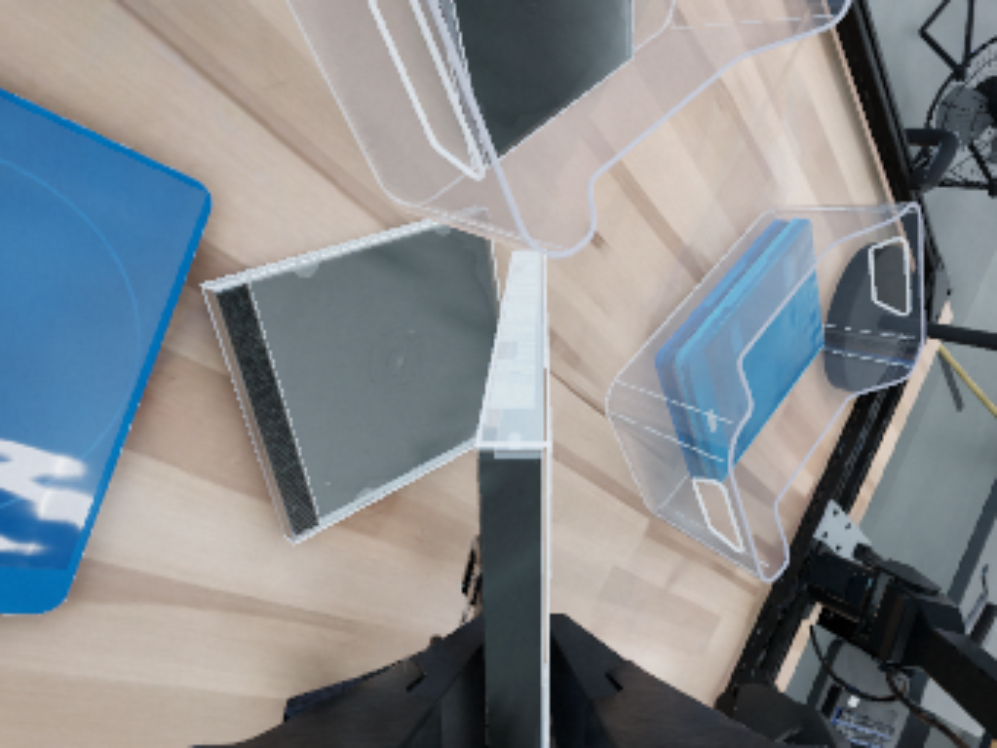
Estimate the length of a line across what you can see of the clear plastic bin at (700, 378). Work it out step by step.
True size ≈ 26.6 cm
Edge pixels: (668, 522), (875, 204)
Apparent size = sqrt((875 - 668)^2 + (522 - 204)^2) = 379 px
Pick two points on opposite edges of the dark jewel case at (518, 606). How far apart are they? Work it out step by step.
True size ≈ 1.0 cm
Edge pixels: (482, 606), (549, 606)
Apparent size = 549 - 482 = 67 px
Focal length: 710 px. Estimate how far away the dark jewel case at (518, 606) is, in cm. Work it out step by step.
Depth = focal length * true size / apparent size = 710 * 1.0 / 67 = 10.6 cm
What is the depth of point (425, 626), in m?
0.421
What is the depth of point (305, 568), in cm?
35.3
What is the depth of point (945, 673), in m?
0.603
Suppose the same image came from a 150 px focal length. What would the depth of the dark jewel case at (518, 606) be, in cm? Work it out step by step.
Depth = focal length * true size / apparent size = 150 * 1.0 / 67 = 2.2 cm
